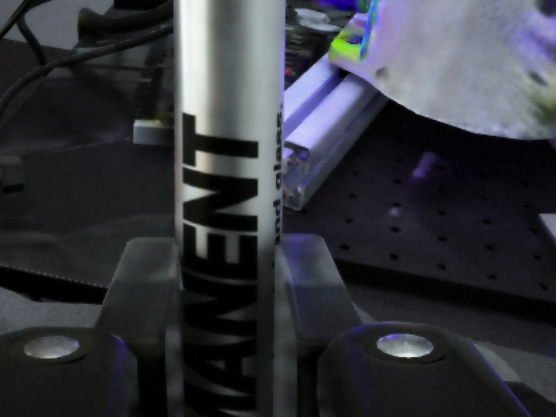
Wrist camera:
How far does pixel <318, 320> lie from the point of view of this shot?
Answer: 2.9 in
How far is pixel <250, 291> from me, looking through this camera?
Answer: 3.8 in
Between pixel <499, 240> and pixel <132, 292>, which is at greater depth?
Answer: pixel <499, 240>
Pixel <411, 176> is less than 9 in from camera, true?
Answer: no
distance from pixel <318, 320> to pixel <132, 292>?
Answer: 0.7 in
